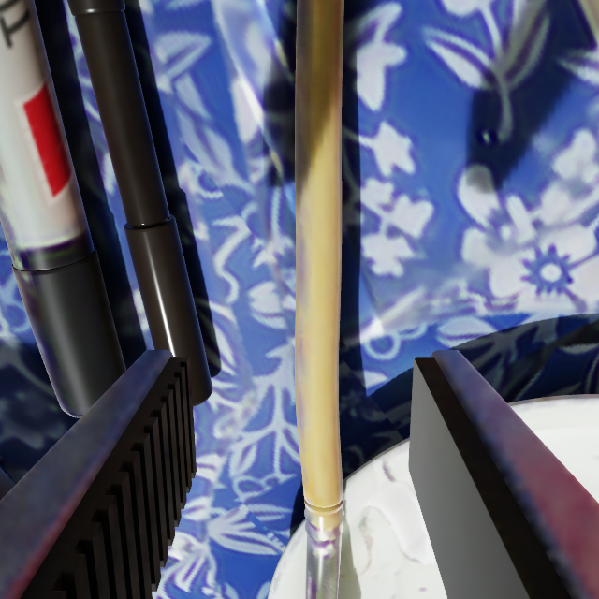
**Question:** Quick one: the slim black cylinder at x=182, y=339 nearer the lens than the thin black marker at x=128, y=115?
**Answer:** Nope

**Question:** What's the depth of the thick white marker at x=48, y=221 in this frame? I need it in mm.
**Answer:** 127 millimeters

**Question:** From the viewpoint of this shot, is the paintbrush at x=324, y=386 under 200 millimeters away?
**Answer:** Yep

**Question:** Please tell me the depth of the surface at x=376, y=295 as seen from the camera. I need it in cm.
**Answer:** 15.0 centimeters

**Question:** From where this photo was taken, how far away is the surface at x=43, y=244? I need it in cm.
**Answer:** 12.9 centimeters

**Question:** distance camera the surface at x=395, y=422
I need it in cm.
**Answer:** 16.6 centimeters

